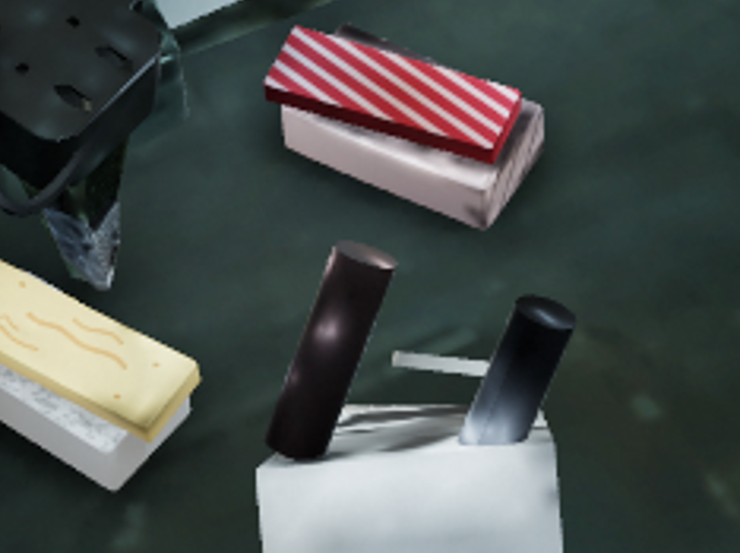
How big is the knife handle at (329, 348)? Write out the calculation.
Real size ~ 5.6 cm
Edges: (289, 457), (368, 247)
Apparent size = sqrt((368 - 289)**2 + (457 - 247)**2) = 224 px
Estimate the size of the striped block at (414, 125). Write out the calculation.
Real size ~ 8.2 cm
Edges: (272, 67), (527, 171)
Apparent size = sqrt((527 - 272)**2 + (171 - 67)**2) = 275 px
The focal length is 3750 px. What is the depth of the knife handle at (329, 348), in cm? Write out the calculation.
Distance from the camera = focal length * real size / apparent size = 3750 * 5.6 / 224 = 93.8 cm
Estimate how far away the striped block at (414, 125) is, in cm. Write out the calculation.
Distance from the camera = focal length * real size / apparent size = 3750 * 8.2 / 275 = 111.8 cm
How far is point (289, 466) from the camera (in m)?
0.92
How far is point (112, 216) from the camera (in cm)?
108.7
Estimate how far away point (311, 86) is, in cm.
111.3
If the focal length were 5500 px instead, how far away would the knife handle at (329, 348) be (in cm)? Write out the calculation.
Distance from the camera = focal length * real size / apparent size = 5500 * 5.6 / 224 = 137.5 cm
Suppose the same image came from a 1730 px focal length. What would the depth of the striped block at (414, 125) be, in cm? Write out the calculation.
Distance from the camera = focal length * real size / apparent size = 1730 * 8.2 / 275 = 51.6 cm
